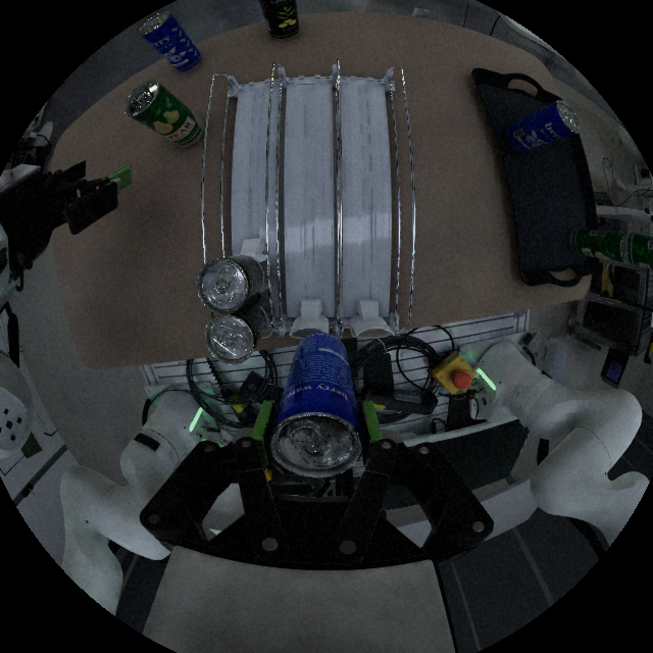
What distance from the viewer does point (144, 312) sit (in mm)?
343

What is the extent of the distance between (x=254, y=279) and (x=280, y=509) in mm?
197

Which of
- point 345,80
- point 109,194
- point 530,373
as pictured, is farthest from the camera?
point 530,373

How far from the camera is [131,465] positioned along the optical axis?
0.30 metres

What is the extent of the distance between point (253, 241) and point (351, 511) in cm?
29.9

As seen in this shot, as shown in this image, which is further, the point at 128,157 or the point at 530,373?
the point at 530,373

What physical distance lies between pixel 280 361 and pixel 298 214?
1.068ft

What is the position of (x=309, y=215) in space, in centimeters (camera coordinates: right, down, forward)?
(-2.1, -14.1, 29.4)

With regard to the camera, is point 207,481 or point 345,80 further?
point 345,80

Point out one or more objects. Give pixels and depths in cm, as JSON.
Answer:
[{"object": "black serving tray", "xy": [538, 183], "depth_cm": 26.8}, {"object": "blue water can", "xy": [324, 425], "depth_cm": 12.3}, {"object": "green soda can", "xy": [582, 237], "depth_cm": 25.7}]

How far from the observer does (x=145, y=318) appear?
1.135ft

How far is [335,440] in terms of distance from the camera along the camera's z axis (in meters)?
0.13

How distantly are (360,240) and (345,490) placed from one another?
43.7cm

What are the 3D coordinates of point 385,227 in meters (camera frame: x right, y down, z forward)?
(0.076, -0.130, 0.298)

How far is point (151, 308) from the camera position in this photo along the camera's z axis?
34.1 centimetres

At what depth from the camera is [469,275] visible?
32.7 cm

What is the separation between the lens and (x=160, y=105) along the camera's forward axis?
150 millimetres

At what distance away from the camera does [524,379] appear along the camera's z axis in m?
0.38
